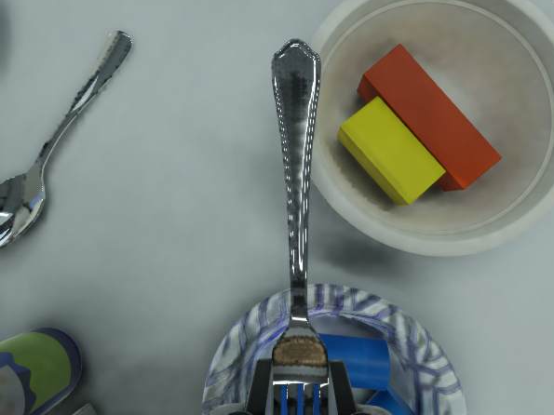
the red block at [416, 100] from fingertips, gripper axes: right by 69 mm, up by 131 mm and forward by 59 mm
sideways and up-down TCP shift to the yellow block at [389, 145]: right by 52 mm and up by 105 mm
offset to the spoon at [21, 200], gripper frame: left by 190 mm, up by 72 mm and forward by 93 mm
